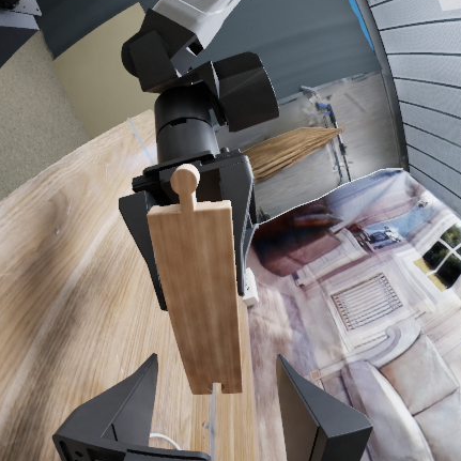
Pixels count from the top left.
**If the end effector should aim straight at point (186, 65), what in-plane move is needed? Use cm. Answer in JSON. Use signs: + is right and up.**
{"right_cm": -3.4, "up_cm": 25.2}

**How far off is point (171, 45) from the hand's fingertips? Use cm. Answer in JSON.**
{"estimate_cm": 25.5}

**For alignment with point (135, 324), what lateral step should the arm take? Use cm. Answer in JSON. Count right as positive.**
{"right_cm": -11.3}

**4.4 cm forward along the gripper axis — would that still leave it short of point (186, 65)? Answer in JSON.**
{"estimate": true}

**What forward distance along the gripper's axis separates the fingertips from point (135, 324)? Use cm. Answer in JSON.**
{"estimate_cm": 18.4}

